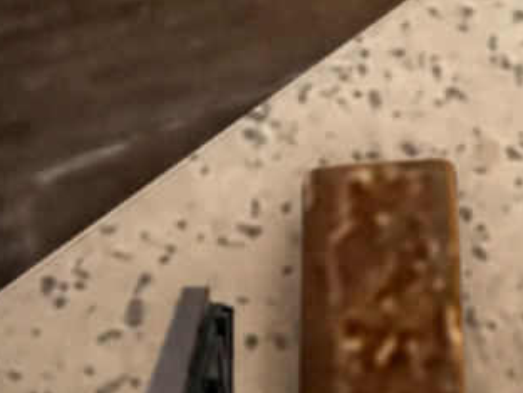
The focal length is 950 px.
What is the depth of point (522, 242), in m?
0.200
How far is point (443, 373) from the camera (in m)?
0.163
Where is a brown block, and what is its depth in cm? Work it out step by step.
Pixel: (372, 314)
Edge pixels: (298, 298), (462, 298)
Size in the image = 462 - 298 = 164 px
Actual size: about 3.0 cm
Distance = focal length * actual size / size in the image = 950 * 3.0 / 164 = 17.4 cm
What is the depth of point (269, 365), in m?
0.191
